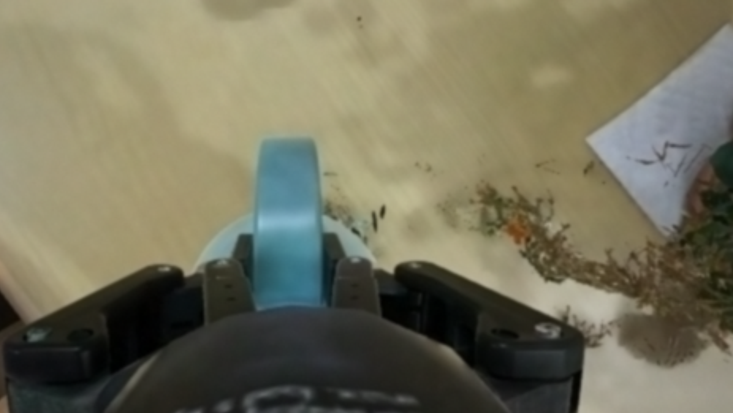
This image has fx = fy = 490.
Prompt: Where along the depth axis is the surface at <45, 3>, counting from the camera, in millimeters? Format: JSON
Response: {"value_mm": 364}

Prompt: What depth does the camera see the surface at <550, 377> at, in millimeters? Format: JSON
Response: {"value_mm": 120}

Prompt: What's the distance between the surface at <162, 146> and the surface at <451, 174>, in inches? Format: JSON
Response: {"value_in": 9.7}

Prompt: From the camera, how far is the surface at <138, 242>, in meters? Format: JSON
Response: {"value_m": 0.394}

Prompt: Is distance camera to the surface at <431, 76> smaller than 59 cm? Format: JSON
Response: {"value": true}

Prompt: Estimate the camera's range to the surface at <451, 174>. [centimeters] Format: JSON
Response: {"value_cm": 42.7}

